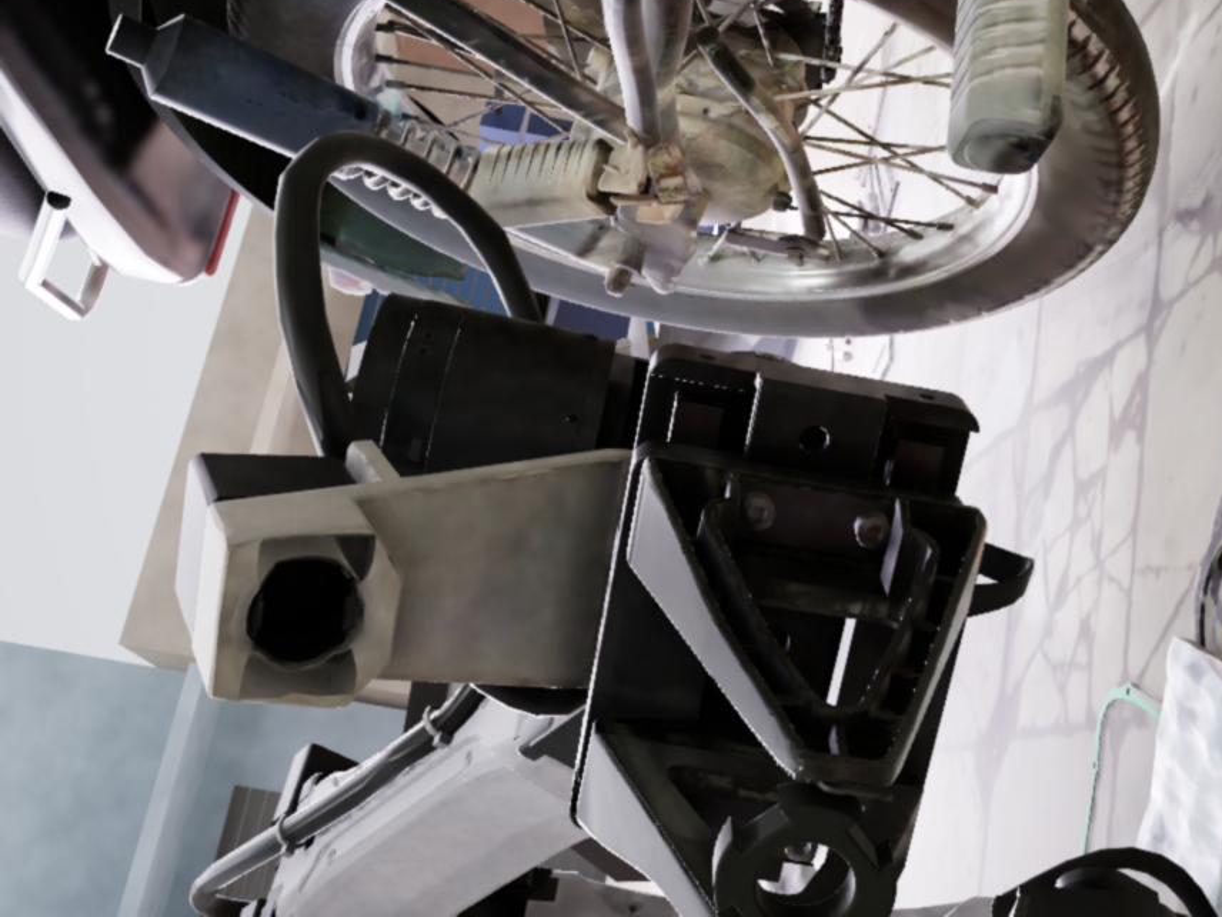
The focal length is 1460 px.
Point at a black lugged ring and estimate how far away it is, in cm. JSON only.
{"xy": [785, 822], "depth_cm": 19.8}
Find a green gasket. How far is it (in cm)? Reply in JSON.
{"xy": [1155, 709], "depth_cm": 89.4}
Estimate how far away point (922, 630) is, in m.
0.24
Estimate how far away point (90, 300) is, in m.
1.30
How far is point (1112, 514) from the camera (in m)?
1.04
